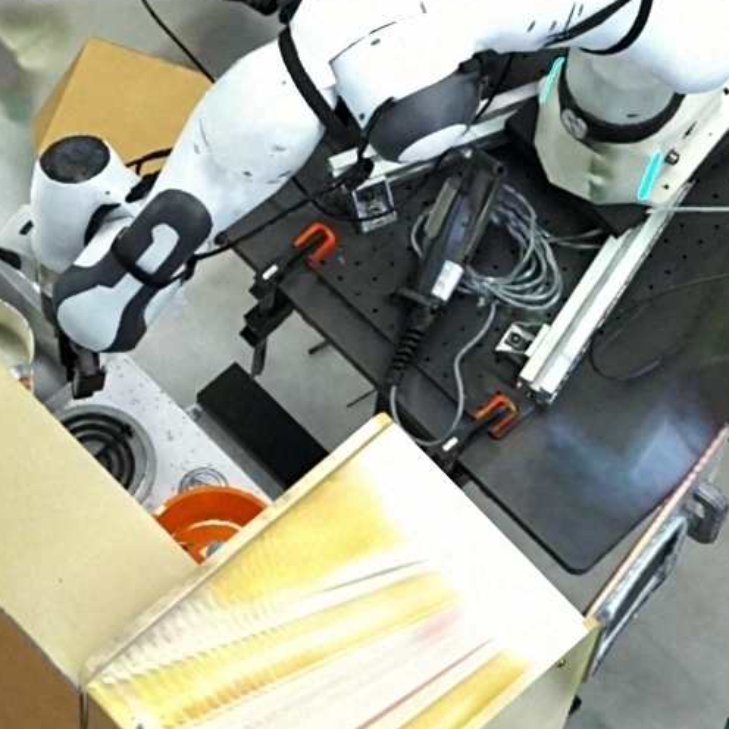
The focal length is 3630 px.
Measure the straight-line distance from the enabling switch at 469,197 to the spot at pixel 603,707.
0.86 metres.

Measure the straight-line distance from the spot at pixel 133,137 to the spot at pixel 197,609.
1.23 metres.

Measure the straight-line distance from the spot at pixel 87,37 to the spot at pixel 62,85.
0.23 metres.

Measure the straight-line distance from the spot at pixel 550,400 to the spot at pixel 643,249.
0.19 metres.

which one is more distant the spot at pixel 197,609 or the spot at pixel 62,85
The spot at pixel 62,85.

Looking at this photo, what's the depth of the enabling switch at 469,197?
3.70 metres.

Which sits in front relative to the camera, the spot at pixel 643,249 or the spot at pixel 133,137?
The spot at pixel 643,249.

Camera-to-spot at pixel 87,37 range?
4.64 metres.

